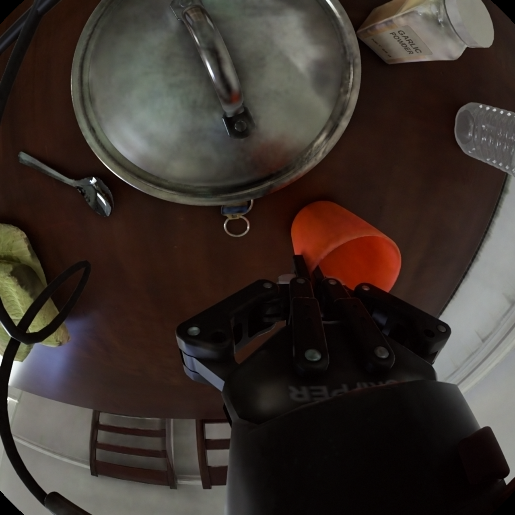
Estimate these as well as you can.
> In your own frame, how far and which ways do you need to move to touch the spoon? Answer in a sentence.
Seen from the gripper's frame, the fingertips reach the spoon by moving 175 mm left, 62 mm up and 22 mm forward.
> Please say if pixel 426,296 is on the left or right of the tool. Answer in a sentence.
In this image, pixel 426,296 sits on the gripper's right.
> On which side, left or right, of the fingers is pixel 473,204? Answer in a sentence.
To reach pixel 473,204, the hand has to go right.
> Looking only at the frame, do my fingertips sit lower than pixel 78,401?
No.
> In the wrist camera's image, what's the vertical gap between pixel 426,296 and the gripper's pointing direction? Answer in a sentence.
From the hand camera's perspective, pixel 426,296 is offset from the gripper centerline by 119 mm down.
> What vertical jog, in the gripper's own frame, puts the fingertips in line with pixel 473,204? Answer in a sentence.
In the wrist view, the vertical jog that puts the tool tip in line with pixel 473,204 is 49 mm up.
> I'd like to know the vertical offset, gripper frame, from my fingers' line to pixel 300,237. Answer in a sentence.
For the arm to point straight at pixel 300,237, its up/down shift in the gripper's own frame is 17 mm up.
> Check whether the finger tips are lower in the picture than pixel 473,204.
Yes.
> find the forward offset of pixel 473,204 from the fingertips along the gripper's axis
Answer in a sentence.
The gripper's remaining advance to be level with pixel 473,204 is 96 mm.
